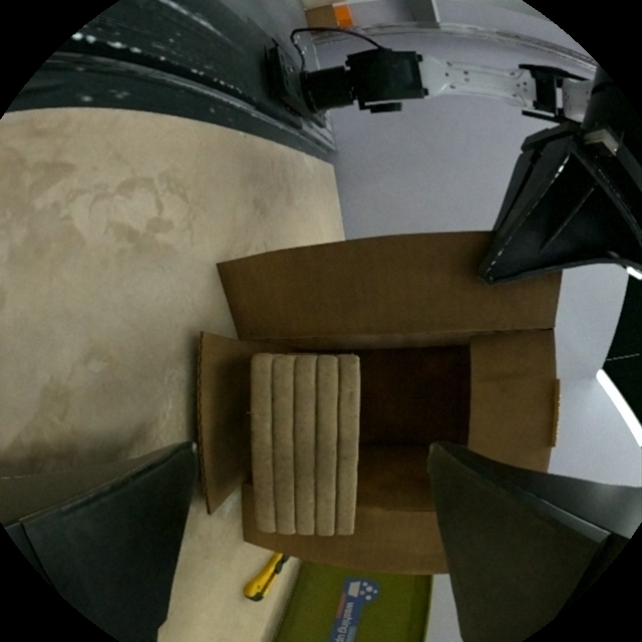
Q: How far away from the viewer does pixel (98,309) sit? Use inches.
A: Around 3.1 in.
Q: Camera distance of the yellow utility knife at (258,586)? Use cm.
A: Looks like 13.6 cm.
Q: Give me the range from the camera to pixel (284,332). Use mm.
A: Roughly 163 mm from the viewpoint.
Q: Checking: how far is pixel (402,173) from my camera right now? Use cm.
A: I'd estimate 52.5 cm.
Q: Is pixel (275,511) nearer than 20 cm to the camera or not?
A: Yes.
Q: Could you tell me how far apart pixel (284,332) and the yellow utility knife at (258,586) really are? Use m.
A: About 0.225 m, straight-line.
